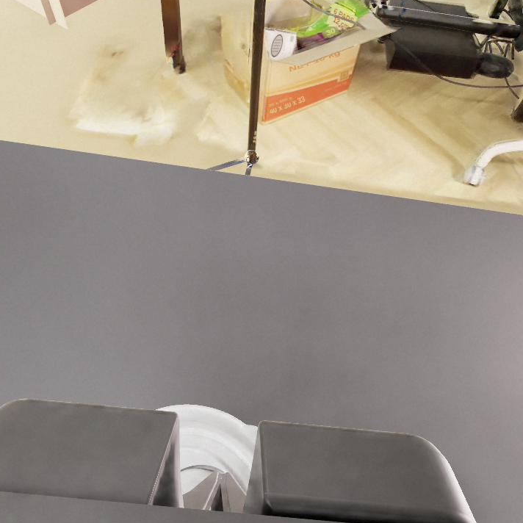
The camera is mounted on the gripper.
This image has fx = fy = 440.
Check the distance from my fingertips to the surface at x=9, y=253. Report lengths in mm. Just the number. 415
